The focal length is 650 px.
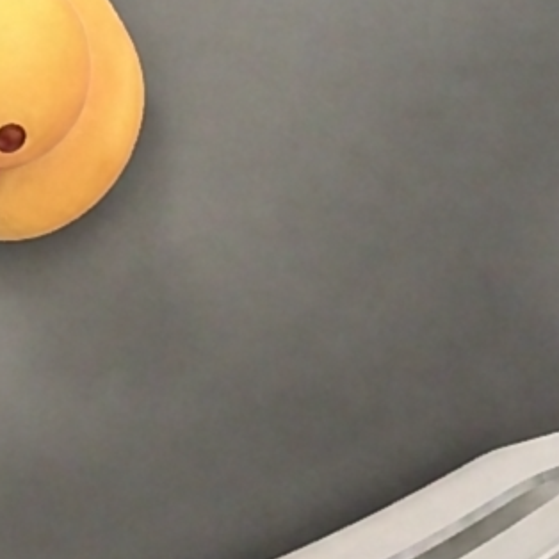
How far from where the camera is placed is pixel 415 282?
180 millimetres

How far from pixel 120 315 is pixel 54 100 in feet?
0.20

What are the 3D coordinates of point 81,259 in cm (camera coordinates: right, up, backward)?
(-4.7, 0.5, -15.0)

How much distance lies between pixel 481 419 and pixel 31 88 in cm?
14.3

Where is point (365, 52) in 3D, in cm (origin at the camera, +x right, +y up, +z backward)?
(2.9, 7.2, -20.0)

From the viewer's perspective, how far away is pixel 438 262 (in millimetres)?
184

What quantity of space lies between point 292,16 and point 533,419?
0.14 m

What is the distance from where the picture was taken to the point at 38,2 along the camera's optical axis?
0.10 metres

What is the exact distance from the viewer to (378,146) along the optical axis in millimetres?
189

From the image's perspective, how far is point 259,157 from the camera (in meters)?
0.17

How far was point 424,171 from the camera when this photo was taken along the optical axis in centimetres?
19.3

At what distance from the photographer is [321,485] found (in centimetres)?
15.4

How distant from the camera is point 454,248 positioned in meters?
0.19
